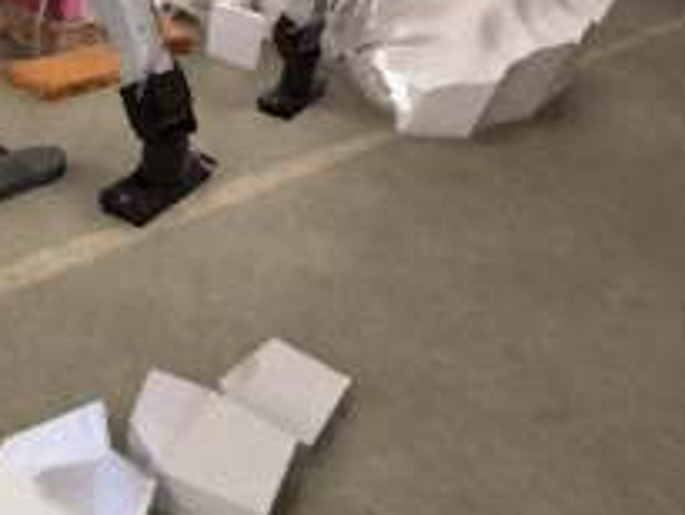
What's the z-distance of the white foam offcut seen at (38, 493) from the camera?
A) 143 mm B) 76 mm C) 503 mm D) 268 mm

C

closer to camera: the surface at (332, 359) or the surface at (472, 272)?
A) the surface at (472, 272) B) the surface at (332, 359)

B

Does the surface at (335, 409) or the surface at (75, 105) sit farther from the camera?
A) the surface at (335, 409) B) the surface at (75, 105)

B

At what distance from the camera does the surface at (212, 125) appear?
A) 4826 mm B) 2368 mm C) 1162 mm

C

